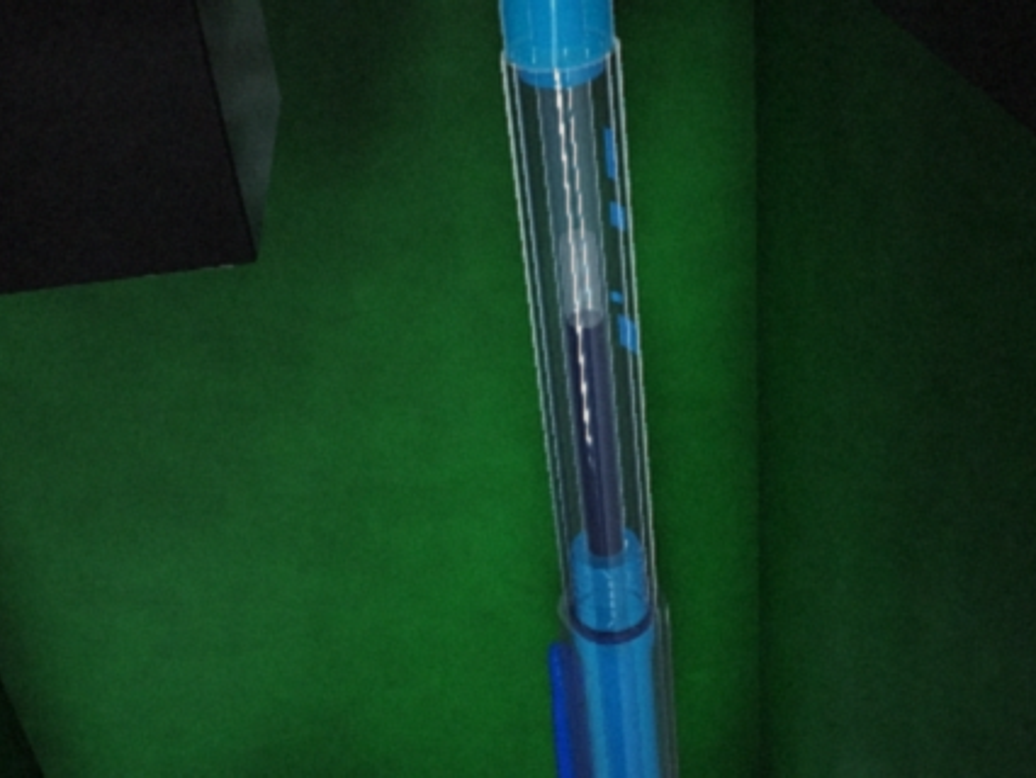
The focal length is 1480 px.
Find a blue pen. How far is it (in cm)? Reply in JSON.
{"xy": [575, 220], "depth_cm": 13.9}
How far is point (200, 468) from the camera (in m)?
0.17
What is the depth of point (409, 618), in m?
0.18
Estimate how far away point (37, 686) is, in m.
0.19
